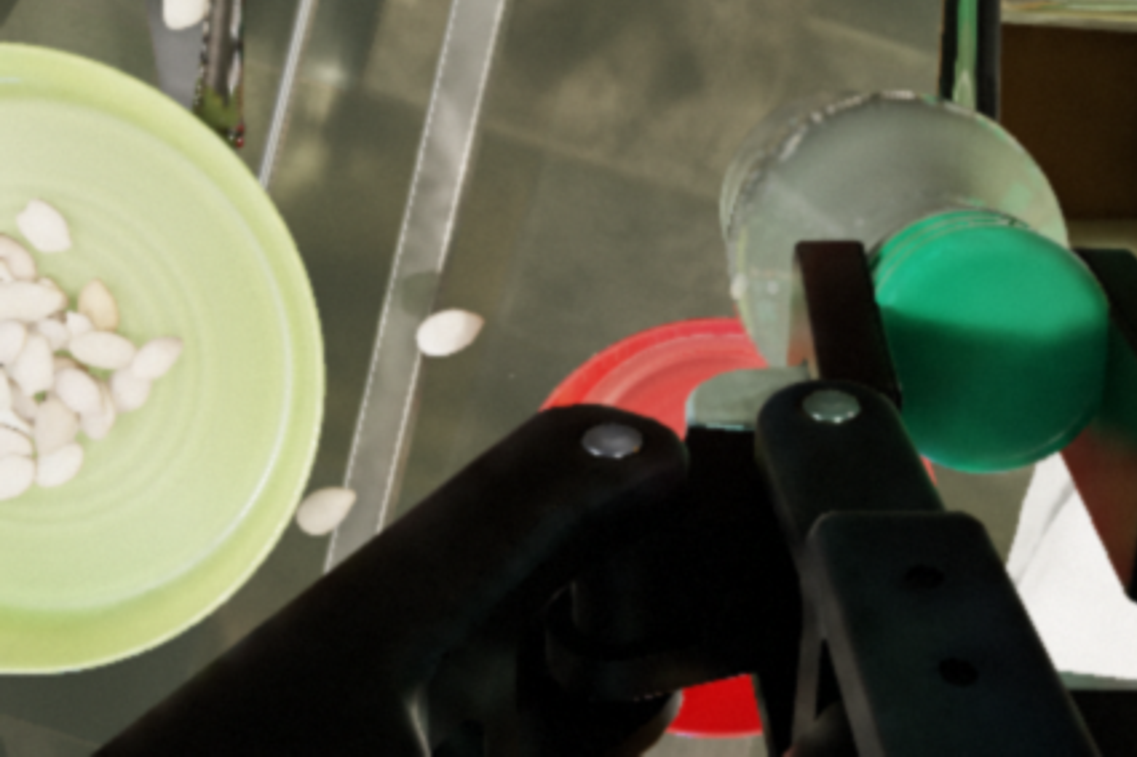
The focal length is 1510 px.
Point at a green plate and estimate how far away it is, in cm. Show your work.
Position in the image: (143, 517)
Edges: (161, 94), (161, 641)
Apparent span = 641 - 94 = 547 px
Real span ≈ 16.3 cm
Distance from the camera = focal length × real span / apparent span = 1510 × 16.3 / 547 = 45.0 cm
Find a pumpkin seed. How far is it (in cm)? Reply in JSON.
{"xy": [100, 343], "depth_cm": 44.6}
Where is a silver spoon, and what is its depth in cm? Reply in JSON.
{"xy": [226, 76], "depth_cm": 43.9}
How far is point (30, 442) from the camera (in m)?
0.45
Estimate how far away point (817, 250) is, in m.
0.16
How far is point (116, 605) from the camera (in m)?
0.47
